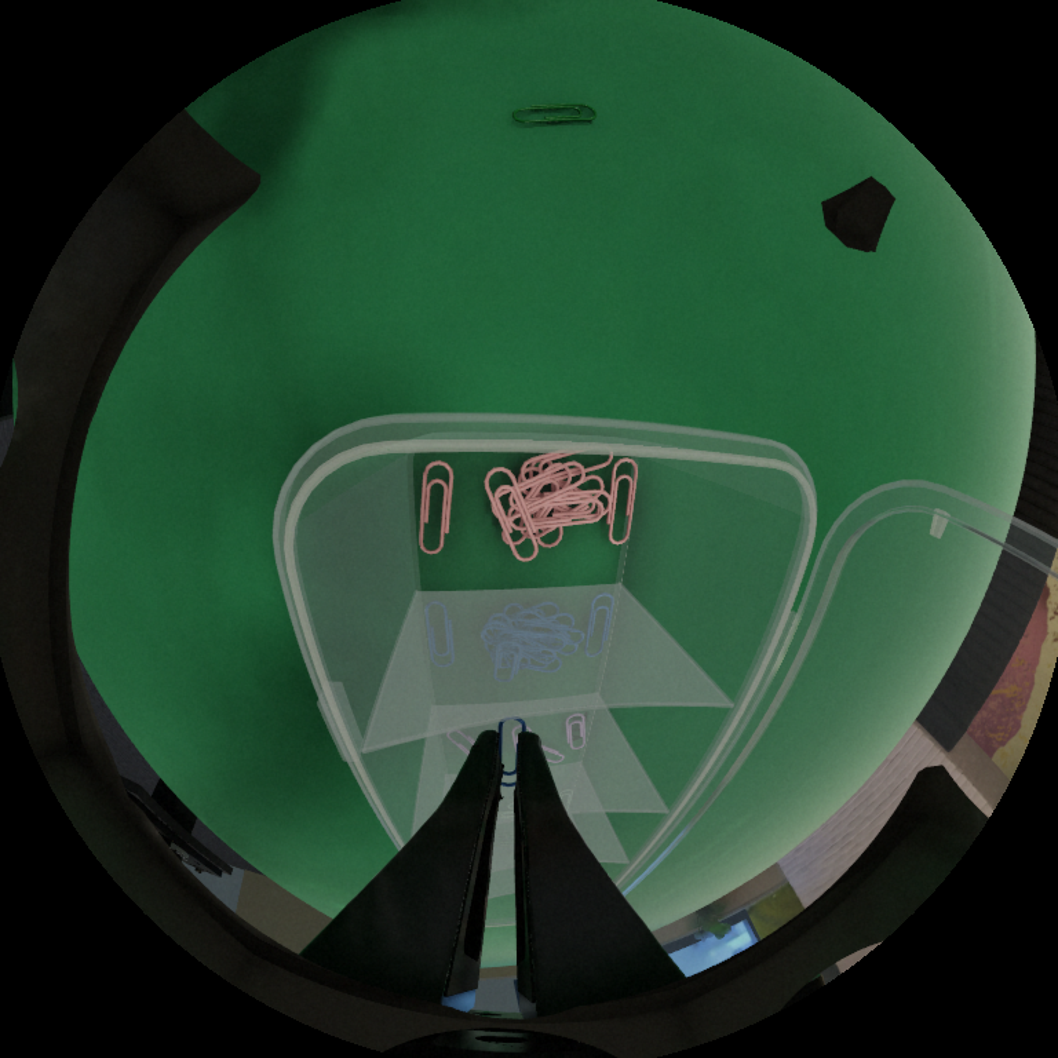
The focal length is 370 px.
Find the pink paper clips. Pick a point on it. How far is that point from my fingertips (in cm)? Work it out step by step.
Where the fingertips would meet: at (508, 745), depth ~ 8.9 cm
Pink paper clips: at (554, 500), depth ~ 10.4 cm
Forward = object depth - fingertip depth = 10.4 - 8.9 = 1.5 cm
Right of the fingertips ~ 1.3 cm
Down from the fingertips ~ -6.6 cm
Total distance = sqrt(forward**2 + right**2 + down**2) = sqrt(1.5**2 + 1.3**2 + (-6.6)**2) = 6.9 cm
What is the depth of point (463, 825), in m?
0.051
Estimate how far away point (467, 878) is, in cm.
3.9
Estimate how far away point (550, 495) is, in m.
0.103
